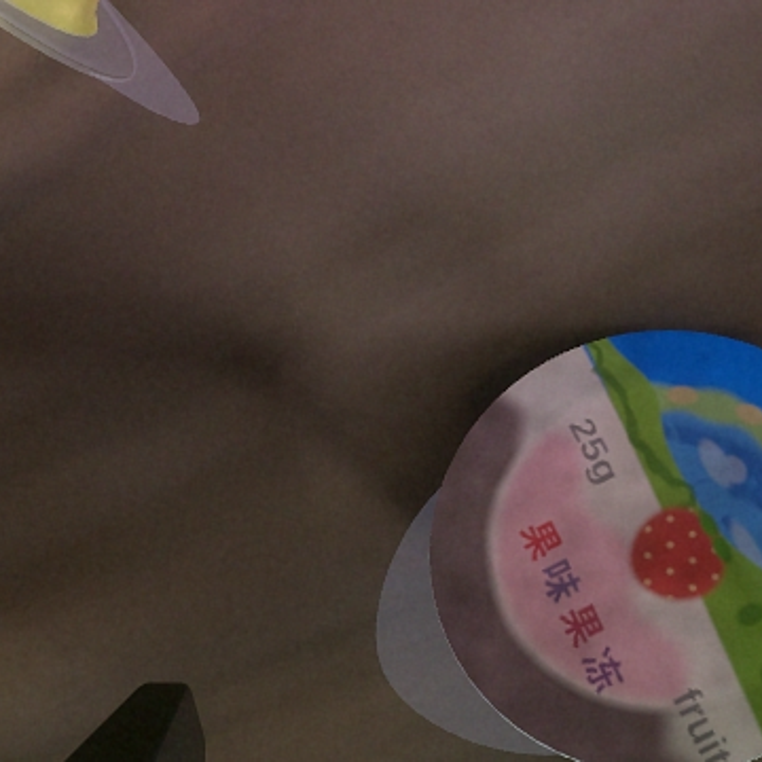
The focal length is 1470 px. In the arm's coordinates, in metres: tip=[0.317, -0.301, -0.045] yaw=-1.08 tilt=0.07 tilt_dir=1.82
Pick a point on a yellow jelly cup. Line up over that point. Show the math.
Yellow jelly cup: pixel (104, 47)
Spot straight below the gripper: (627, 378)
Error right in the image ≈ -0.043 m
Error up in the image ≈ 0.049 m
Image right, in the arm's axes = (cos(yaw), sin(yaw)) = (cos(-1.08), sin(-1.08)) = (0.471, -0.882)
Image up, in the arm's axes = (-sin(yaw), cos(yaw)) = (0.882, 0.471)
Move = error right * image right + error up * image up = -0.043 * (0.471, -0.882) + 0.049 * (0.882, 0.471) = (0.023, 0.061) m
New position = tip + move = (0.317, -0.301) + (0.023, 0.061) = (0.340, -0.240) m
Length of the move = sqrt(0.023^2 + 0.061^2) = 0.065 m
Lined up before the move (within 0.02 m)? 0.065 >= 0.02, so no
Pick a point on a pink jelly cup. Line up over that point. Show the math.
Pink jelly cup: pixel (672, 477)
Spot straight below the gripper: (627, 378)
Error right in the image ≈ 0.005 m
Error up in the image ≈ -0.004 m
Image right, in the arm's axes = (cos(yaw), sin(yaw)) = (cos(-1.08), sin(-1.08)) = (0.471, -0.882)
Image up, in the arm's axes = (-sin(yaw), cos(yaw)) = (0.882, 0.471)
Move = error right * image right + error up * image up = 0.005 * (0.471, -0.882) + (-0.004) * (0.882, 0.471) = (-0.001, -0.006) m
New position = tip + move = (0.317, -0.301) + (-0.001, -0.006) = (0.316, -0.307) m
Length of the move = sqrt((-0.001)^2 + (-0.006)^2) = 0.006 m
Lined up before the move (within 0.02 m)? 0.006 < 0.02, so yes
